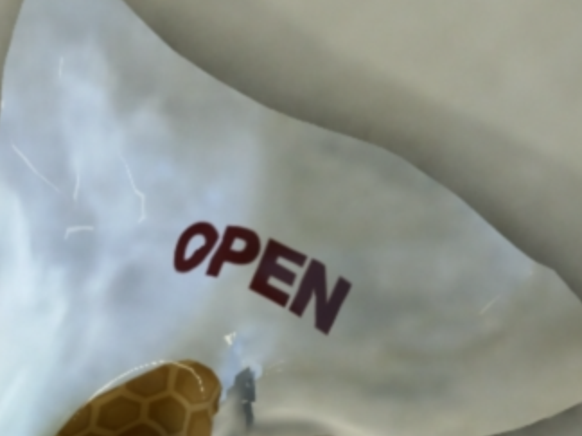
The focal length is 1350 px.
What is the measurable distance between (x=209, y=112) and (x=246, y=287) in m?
0.018

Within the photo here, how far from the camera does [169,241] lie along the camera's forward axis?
0.120m

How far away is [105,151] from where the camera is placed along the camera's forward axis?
124mm

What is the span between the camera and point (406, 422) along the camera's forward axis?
124 millimetres

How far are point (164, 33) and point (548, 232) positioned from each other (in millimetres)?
47

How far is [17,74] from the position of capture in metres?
0.129

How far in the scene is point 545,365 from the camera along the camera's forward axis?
0.415ft

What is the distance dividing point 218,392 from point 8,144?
0.034 metres

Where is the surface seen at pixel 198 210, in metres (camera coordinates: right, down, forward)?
(-0.008, -0.001, 0.120)

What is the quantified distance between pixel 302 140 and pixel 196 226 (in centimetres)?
1.3

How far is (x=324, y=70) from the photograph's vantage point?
0.485 feet

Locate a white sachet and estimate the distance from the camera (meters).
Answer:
(216, 340), 0.115 meters

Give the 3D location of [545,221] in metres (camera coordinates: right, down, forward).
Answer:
(0.027, 0.000, 0.146)

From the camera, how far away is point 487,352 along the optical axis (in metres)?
0.122

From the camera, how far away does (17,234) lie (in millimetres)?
131
